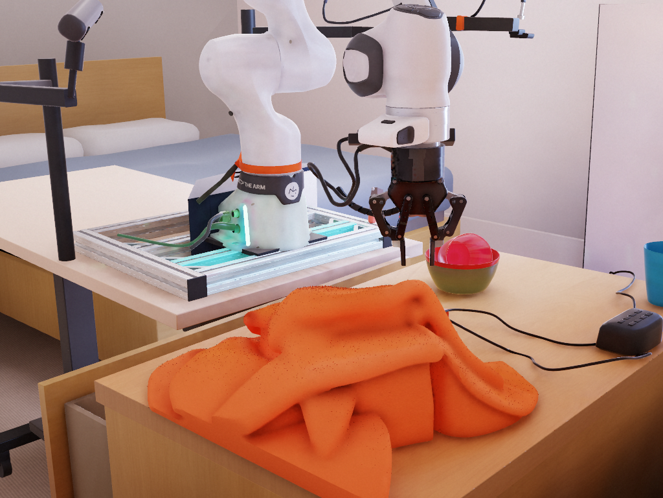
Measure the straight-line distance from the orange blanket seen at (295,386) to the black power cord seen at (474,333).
37.2cm
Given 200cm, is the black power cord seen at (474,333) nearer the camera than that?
Yes
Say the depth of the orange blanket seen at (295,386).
83.9cm
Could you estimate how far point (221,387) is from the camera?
92.8cm
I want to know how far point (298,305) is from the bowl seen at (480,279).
48.2cm
